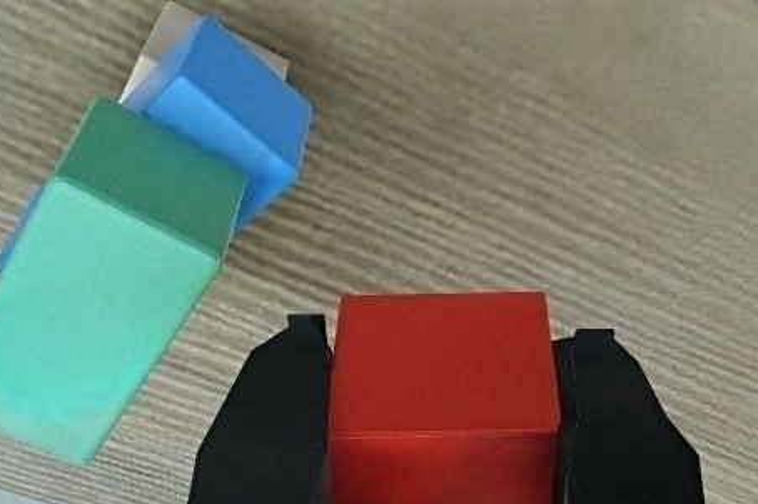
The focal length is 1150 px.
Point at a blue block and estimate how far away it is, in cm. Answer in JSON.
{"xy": [226, 117], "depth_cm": 20.4}
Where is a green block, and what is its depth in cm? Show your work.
Location: (34, 383)
Opposite edges: (22, 440), (180, 136)
Apparent size = sqrt((180 - 22)^2 + (440 - 136)^2) = 343 px
True size: about 6.2 cm
Depth = focal length * true size / apparent size = 1150 * 6.2 / 343 = 20.8 cm
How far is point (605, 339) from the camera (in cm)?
15.3
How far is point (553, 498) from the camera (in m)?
0.14
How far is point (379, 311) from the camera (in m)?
0.16
